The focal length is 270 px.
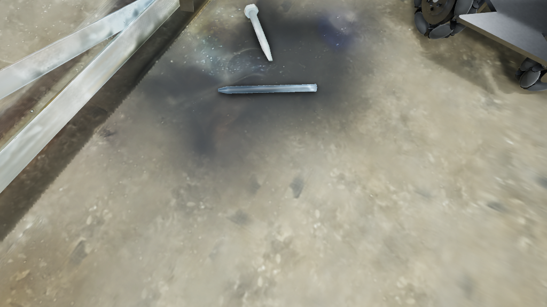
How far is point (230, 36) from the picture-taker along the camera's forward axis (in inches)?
25.30

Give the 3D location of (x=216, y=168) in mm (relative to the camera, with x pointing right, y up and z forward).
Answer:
(-112, -29, 524)

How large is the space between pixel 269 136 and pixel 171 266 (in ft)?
0.988

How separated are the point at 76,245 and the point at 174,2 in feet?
1.659

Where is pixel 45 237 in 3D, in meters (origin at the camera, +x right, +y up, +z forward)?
(-0.402, -0.149, 0.468)

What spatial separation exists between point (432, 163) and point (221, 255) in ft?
1.486

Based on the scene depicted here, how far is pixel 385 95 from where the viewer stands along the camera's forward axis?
599 mm

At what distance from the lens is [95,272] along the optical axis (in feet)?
1.481

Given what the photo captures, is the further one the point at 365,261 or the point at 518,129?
the point at 518,129

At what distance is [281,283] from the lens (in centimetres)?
45.6

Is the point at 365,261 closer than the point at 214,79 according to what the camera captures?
Yes

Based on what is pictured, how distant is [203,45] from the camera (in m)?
0.630

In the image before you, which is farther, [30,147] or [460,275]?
[460,275]

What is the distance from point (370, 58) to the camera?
634 mm

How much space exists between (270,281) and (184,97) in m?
0.410

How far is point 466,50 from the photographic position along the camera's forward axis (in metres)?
0.653

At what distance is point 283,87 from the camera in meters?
0.578
